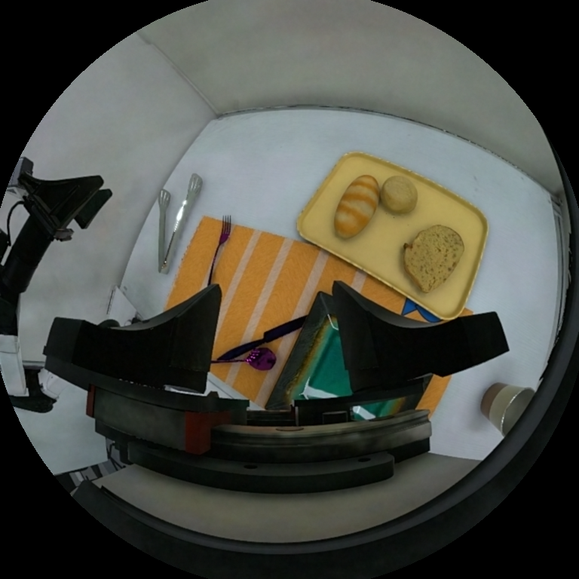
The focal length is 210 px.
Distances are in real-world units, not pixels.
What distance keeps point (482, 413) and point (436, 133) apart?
57.2 centimetres

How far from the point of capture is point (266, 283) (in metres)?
0.354

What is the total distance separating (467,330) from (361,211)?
29.5 centimetres

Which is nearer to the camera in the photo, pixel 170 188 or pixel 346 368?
pixel 346 368

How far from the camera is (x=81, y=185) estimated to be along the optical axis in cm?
12.7

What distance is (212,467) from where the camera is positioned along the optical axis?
0.024 m

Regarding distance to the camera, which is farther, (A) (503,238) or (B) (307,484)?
(A) (503,238)

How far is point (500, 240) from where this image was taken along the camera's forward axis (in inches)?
9.02

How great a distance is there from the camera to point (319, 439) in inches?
1.24

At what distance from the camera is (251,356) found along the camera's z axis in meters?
0.334

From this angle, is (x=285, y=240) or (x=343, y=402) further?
(x=285, y=240)

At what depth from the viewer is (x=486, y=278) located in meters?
0.234

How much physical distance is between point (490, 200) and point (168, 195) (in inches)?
32.61

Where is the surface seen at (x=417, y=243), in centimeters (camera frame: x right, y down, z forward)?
(19.0, -6.9, 26.2)

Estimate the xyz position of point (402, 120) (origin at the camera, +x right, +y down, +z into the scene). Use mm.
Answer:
(282, -423, 340)

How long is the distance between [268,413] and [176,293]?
410 mm

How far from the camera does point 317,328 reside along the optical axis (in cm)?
29.6
